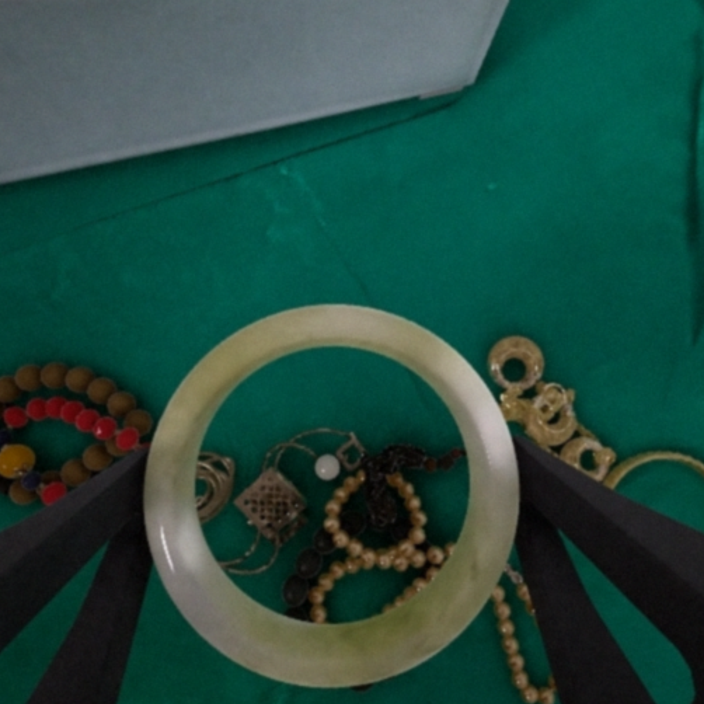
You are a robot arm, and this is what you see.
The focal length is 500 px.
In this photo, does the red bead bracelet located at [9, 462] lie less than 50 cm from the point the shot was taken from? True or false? true
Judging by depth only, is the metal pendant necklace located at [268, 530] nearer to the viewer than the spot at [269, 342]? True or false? false
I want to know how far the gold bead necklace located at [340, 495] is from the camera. 22.8 cm
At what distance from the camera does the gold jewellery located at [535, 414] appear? 23.7 cm
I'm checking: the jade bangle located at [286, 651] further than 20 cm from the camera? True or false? false
